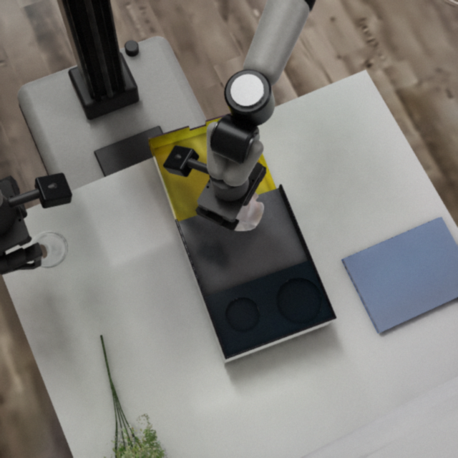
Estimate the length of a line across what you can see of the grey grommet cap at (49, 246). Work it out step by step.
Actual span: about 5.9 cm
Edge pixels: (44, 234), (57, 262)
Span in the image = sqrt((57 - 44)^2 + (262 - 234)^2) = 31 px
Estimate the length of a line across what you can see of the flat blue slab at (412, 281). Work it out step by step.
Actual span: about 14.5 cm
Edge pixels: (392, 237), (425, 311)
Span in the image = sqrt((425 - 392)^2 + (311 - 237)^2) = 81 px
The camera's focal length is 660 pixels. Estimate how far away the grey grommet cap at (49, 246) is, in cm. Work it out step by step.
Distance from the camera = focal length * actual span / span in the image = 660 * 5.9 / 31 = 125.6 cm
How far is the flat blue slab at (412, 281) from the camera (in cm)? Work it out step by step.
Distance from the camera = focal length * actual span / span in the image = 660 * 14.5 / 81 = 118.1 cm
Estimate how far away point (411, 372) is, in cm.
117.3
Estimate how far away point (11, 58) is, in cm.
213.3
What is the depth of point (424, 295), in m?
1.202
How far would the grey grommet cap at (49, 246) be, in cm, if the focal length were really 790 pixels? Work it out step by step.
Distance from the camera = focal length * actual span / span in the image = 790 * 5.9 / 31 = 150.4 cm
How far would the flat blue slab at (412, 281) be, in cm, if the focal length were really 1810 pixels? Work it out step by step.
Distance from the camera = focal length * actual span / span in the image = 1810 * 14.5 / 81 = 324.0 cm
